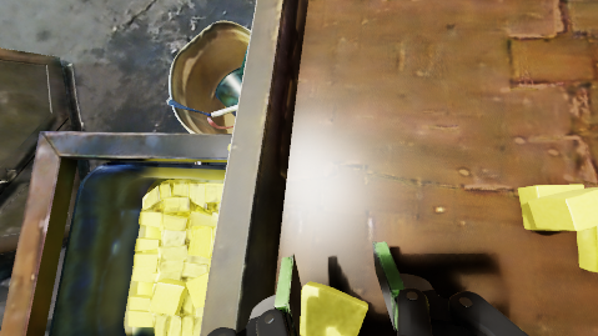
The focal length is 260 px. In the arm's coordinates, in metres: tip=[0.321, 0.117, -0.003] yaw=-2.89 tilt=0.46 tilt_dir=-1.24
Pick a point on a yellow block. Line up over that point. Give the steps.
Yellow block: at (583, 214)
Where the gripper would land: (337, 242)
Error right in the image ~ 0.157 m
Error up in the image ~ 0.005 m
Image right, in the arm's axes = (cos(yaw), sin(yaw)) = (cos(-2.89), sin(-2.89)) = (-0.969, -0.249)
Image up, in the arm's axes = (-sin(yaw), cos(yaw)) = (0.249, -0.969)
Move = error right * image right + error up * image up = 0.157 * (-0.969, -0.249) + 0.005 * (0.249, -0.969) = (-0.151, -0.044) m
Goal = tip + move = (0.321, 0.117) + (-0.151, -0.044) = (0.170, 0.073) m
Distance to move = sqrt((-0.151)**2 + (-0.044)**2) = 0.157 m
Lined up before moving (within 0.02 m)? 0.157 >= 0.02, so no
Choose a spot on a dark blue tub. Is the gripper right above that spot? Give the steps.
Dark blue tub: at (107, 236)
Where the gripper would land: (337, 242)
Error right in the image ~ -0.319 m
Error up in the image ~ 0.036 m
Image right, in the arm's axes = (cos(yaw), sin(yaw)) = (cos(-2.89), sin(-2.89)) = (-0.969, -0.249)
Image up, in the arm's axes = (-sin(yaw), cos(yaw)) = (0.249, -0.969)
Move = error right * image right + error up * image up = -0.319 * (-0.969, -0.249) + 0.036 * (0.249, -0.969) = (0.318, 0.045) m
Goal = tip + move = (0.321, 0.117) + (0.318, 0.045) = (0.639, 0.162) m
Distance to move = sqrt(0.318**2 + 0.045**2) = 0.321 m
Lined up (within 0.02 m)? 0.321 >= 0.02, so no
